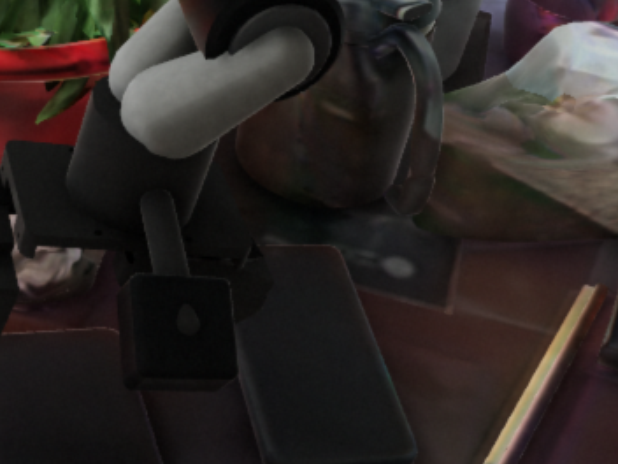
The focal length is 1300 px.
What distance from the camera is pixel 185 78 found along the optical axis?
505 mm

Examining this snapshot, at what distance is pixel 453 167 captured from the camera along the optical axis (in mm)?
781

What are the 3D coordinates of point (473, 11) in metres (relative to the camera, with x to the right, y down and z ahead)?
(0.118, -0.159, 0.937)

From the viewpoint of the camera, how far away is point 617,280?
813 millimetres

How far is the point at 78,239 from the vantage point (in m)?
0.531

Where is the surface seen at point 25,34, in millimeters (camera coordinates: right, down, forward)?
(-147, -103, 670)

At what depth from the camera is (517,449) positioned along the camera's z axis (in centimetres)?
66.8

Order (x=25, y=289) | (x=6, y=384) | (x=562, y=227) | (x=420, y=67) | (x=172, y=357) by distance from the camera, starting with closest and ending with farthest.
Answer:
1. (x=172, y=357)
2. (x=6, y=384)
3. (x=25, y=289)
4. (x=420, y=67)
5. (x=562, y=227)

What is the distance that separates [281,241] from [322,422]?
164mm

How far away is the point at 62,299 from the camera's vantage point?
70.0cm

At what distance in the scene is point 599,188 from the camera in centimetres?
81.3

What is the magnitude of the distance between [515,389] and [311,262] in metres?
0.135

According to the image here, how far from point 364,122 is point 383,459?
22.6 cm

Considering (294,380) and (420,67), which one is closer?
(294,380)

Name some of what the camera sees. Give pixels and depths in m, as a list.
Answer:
- dark teapot [362, 152]: 0.795 m

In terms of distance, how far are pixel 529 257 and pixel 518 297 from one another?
0.043 metres

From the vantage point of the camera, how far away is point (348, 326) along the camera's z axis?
71.3 centimetres
